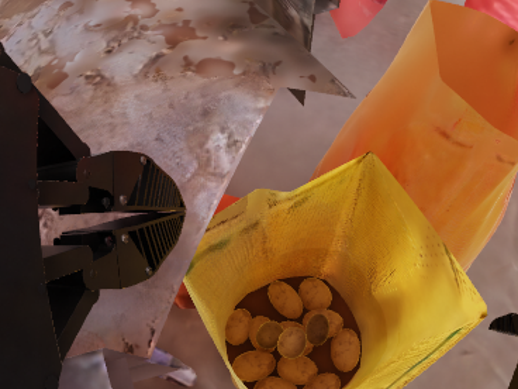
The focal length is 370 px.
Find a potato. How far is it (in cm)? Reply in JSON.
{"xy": [296, 344], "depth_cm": 44.6}
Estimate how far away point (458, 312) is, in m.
0.290
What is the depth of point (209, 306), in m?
0.414
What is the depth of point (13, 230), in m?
0.061
